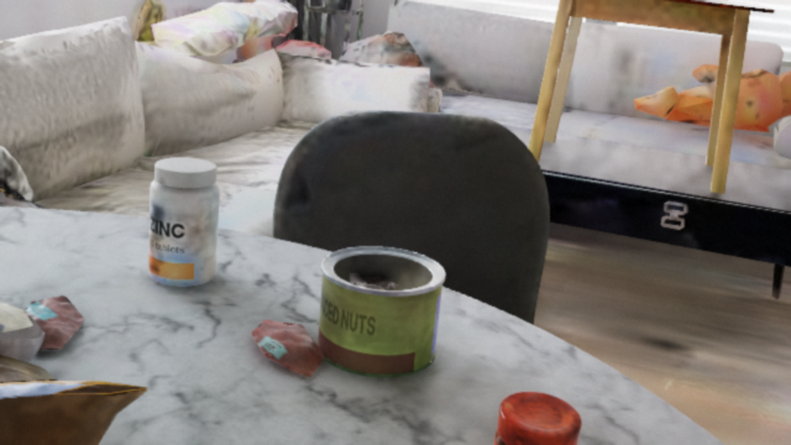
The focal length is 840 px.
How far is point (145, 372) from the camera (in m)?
0.538
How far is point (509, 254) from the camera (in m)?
1.280
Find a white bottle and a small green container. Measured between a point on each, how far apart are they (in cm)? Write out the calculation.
White bottle: pixel (183, 183), depth ≈ 64.5 cm
Small green container: pixel (387, 297), depth ≈ 54.5 cm
Gap in the image plane ≈ 17.6 cm
Depth gap = 64.5 - 54.5 = 10.0 cm
Straight-line distance = sqrt(gap in the image plane^2 + depth gap^2) = sqrt(17.6^2 + 10.0^2) = 20.2 cm
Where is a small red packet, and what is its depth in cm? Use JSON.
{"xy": [294, 340], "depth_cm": 58.3}
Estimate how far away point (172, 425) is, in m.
0.484
